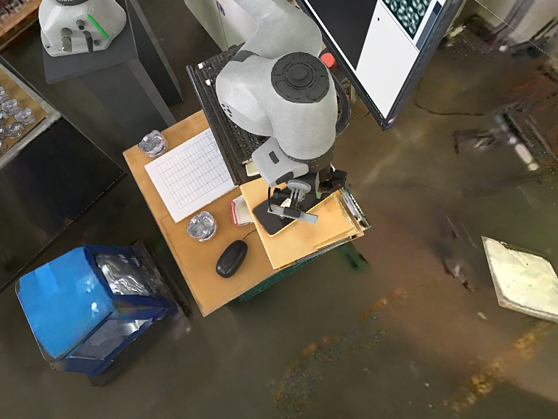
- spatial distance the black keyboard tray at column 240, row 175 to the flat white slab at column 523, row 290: 130 cm
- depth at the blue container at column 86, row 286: 113 cm
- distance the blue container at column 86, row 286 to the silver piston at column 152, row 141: 49 cm
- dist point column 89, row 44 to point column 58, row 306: 76 cm
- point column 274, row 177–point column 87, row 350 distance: 104 cm
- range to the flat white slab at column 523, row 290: 147 cm
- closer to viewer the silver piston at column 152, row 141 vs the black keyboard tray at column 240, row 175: the black keyboard tray
